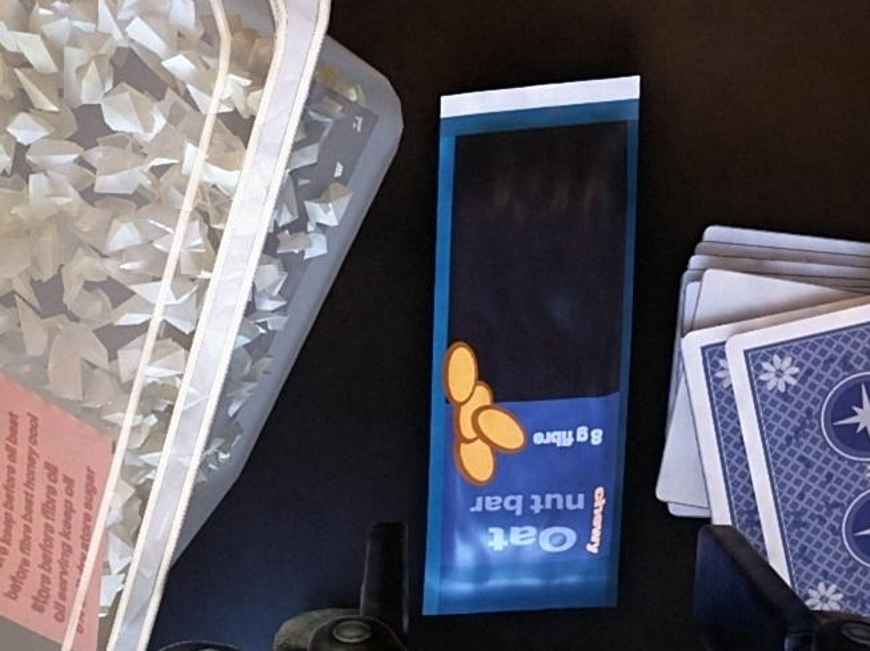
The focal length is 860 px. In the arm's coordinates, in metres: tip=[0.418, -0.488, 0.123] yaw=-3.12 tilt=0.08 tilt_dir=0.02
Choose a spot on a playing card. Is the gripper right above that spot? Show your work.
Playing card: at (721, 451)
Where the gripper would land: (531, 465)
Error right in the picture ≈ 0.049 m
Error up in the picture ≈ 0.003 m
Picture right, in the arm's axes = (cos(yaw), sin(yaw)) = (cos(-3.12), sin(-3.12)) = (-1.000, -0.022)
Picture up, in the arm's axes = (-sin(yaw), cos(yaw)) = (0.022, -1.000)
Move = error right × picture right + error up × picture up = 0.049 × (-1.000, -0.022) + 0.003 × (0.022, -1.000) = (-0.049, -0.004) m
Target = tip + move = (0.418, -0.488) + (-0.049, -0.004) = (0.369, -0.492) m
Length of the move = √((-0.049)² + (-0.004)²) = 0.049 m
Lined up (within 0.02 m)? 0.049 ≥ 0.02, so no
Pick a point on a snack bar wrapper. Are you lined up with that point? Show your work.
Snack bar wrapper: at (496, 486)
Where the gripper would land: (531, 465)
Error right in the picture ≈ -0.009 m
Error up in the picture ≈ -0.006 m
Picture right, in the arm's axes = (cos(yaw), sin(yaw)) = (cos(-3.12), sin(-3.12)) = (-1.000, -0.022)
Picture up, in the arm's axes = (-sin(yaw), cos(yaw)) = (0.022, -1.000)
Move = error right × picture right + error up × picture up = -0.009 × (-1.000, -0.022) + (-0.006) × (0.022, -1.000) = (0.009, 0.006) m
Target = tip + move = (0.418, -0.488) + (0.009, 0.006) = (0.427, -0.482) m
Length of the move = √(0.009² + 0.006²) = 0.011 m
Lined up (within 0.02 m)? 0.011 < 0.02, so yes
